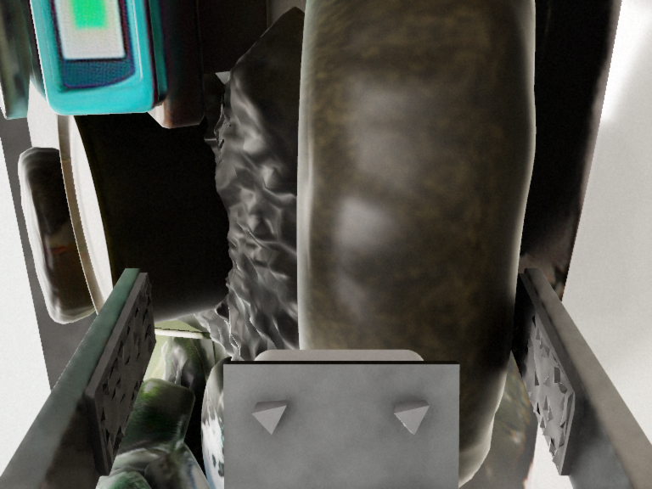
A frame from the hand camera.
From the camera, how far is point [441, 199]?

166 mm

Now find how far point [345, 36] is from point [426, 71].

24 mm

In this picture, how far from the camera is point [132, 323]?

180 mm

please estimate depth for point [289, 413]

86 mm

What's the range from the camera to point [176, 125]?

485 mm

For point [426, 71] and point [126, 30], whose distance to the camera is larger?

point [126, 30]

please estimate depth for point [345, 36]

179 mm

